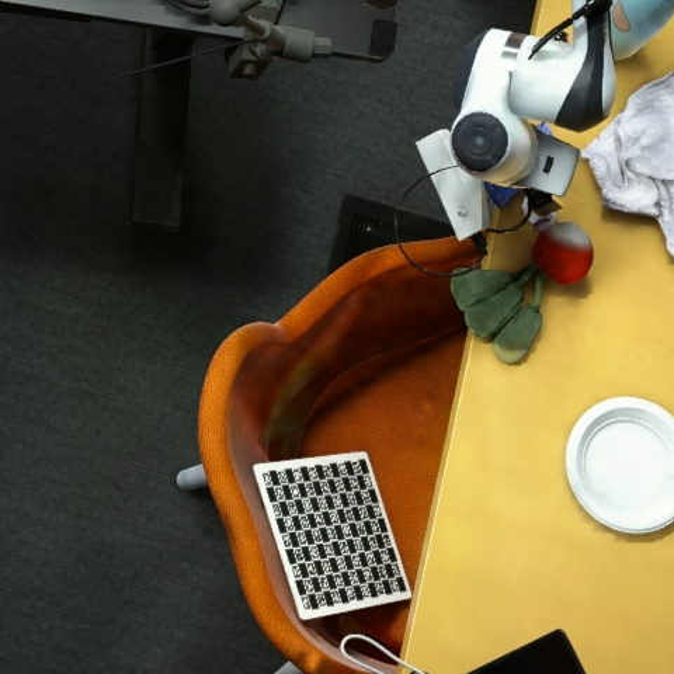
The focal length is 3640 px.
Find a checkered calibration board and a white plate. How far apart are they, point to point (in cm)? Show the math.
Checkered calibration board: pixel (325, 501), depth ≈ 459.9 cm
White plate: pixel (622, 476), depth ≈ 452.0 cm
Gap across the image ≈ 37.4 cm
Depth gap = 459.9 − 452.0 = 7.9 cm
Distance = √(gap across the image² + depth gap²) = √(37.4² + 7.9²) = 38.2 cm
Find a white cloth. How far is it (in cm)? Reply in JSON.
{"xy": [655, 146], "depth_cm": 461.7}
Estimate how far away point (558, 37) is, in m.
4.290
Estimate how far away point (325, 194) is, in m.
5.293
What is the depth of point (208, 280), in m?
5.210
